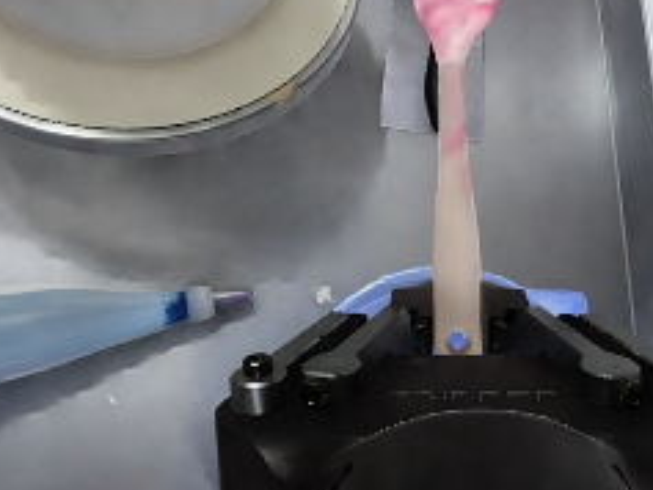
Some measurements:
Q: Give me the range from the camera to the cake turntable at <191, 139>. No need to be exact. Reply in plain English.
A: The depth of the cake turntable at <191, 139> is 16 inches.
Q: Would the spot at pixel <265, 295> be more than 10 inches from the camera in this shot?
A: yes
Q: Need to know the nearer one: the spot at pixel <252, 419> or the cream round cake board at <34, 89>. Reply in plain English.
A: In the depth comparison of the spot at pixel <252, 419> and the cream round cake board at <34, 89>, the closer one is the spot at pixel <252, 419>.
Q: Depth to the spot at pixel <191, 59>, please. No need to be exact. Reply in plain English.
A: As far as I can tell, the spot at pixel <191, 59> is 16 inches from the camera.
Q: Of the spot at pixel <243, 12> and the spot at pixel <381, 147>, which has the smaller depth? Reply in plain English.
A: The nearer to the camera, of the spot at pixel <243, 12> and the spot at pixel <381, 147>, is the spot at pixel <243, 12>.
